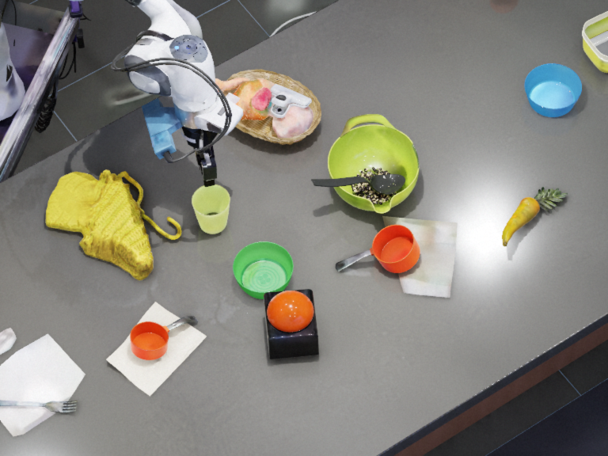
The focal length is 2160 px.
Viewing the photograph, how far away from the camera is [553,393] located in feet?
16.964

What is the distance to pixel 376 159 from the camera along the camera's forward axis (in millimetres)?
4427

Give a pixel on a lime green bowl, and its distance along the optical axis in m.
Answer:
(353,144), 4.410 m

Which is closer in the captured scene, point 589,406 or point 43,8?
point 43,8

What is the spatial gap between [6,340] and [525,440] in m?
1.440

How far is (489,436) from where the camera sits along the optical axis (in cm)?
511.0

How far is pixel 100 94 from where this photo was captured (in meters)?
5.713

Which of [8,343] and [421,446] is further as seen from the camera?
[421,446]

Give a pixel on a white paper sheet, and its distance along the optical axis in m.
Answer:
[20,378], 4.173 m

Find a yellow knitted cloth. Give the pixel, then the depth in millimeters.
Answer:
(119, 237), 4289 millimeters

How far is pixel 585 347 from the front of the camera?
5202 millimetres

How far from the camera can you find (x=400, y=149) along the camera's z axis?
4.403 metres

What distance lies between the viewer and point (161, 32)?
13.458 ft

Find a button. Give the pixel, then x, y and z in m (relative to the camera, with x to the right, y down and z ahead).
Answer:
[283, 311], at (-0.038, 0.159, 4.108)

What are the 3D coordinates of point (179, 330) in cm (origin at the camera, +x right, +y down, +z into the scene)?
(-24.4, 20.1, 422.4)

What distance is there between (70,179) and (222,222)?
334 millimetres

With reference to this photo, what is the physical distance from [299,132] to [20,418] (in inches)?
32.49

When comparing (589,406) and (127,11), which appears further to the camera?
(127,11)

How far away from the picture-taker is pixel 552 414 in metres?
5.139

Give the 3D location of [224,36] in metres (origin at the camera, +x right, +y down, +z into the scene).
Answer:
(-0.214, -0.515, 5.812)

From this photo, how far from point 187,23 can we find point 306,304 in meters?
0.583
